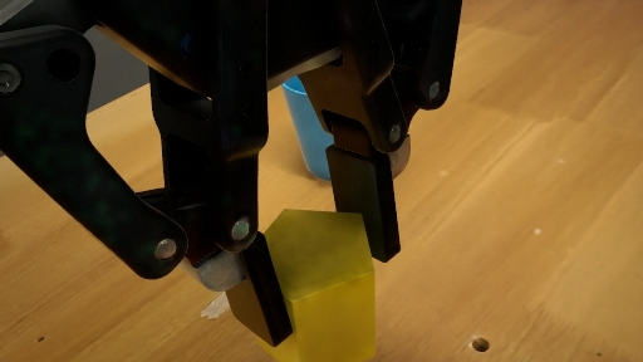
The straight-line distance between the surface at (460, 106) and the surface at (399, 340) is 262 mm.
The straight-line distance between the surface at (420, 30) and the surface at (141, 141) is 411 mm.
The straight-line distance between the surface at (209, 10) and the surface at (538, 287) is 299 mm.
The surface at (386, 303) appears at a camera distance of 356 mm.
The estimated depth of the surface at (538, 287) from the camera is 354 mm.
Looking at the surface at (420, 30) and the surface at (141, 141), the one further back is the surface at (141, 141).
